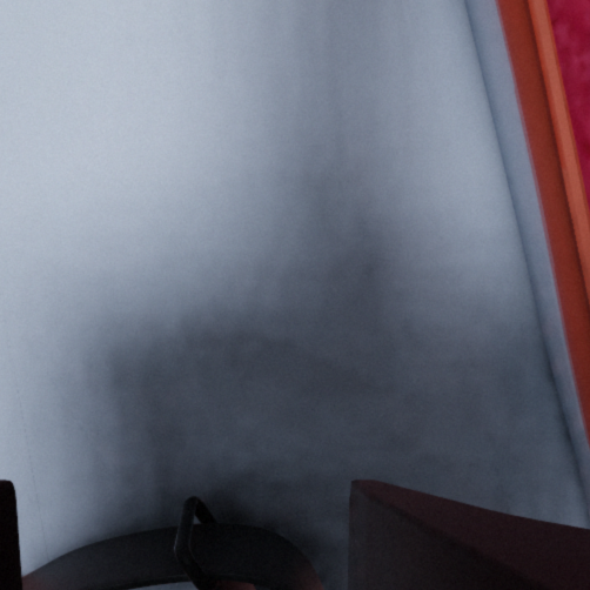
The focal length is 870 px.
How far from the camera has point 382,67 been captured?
0.144 m

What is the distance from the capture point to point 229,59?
14.3cm

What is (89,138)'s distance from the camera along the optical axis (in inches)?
5.80

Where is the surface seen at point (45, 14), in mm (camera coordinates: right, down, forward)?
(-41, -46, 142)

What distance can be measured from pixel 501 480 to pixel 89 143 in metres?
0.096

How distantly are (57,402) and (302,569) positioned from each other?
54 millimetres

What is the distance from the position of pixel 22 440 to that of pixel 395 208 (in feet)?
0.262

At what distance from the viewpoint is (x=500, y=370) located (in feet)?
0.518

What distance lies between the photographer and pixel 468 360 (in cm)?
15.7

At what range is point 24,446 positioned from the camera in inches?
6.33

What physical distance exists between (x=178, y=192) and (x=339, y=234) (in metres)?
0.028

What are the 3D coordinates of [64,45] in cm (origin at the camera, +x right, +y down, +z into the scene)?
(-3.8, -4.1, 14.3)

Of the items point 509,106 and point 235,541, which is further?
point 235,541

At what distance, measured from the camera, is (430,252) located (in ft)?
0.498

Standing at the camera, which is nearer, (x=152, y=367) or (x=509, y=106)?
(x=509, y=106)

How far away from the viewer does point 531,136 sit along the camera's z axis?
0.128 metres
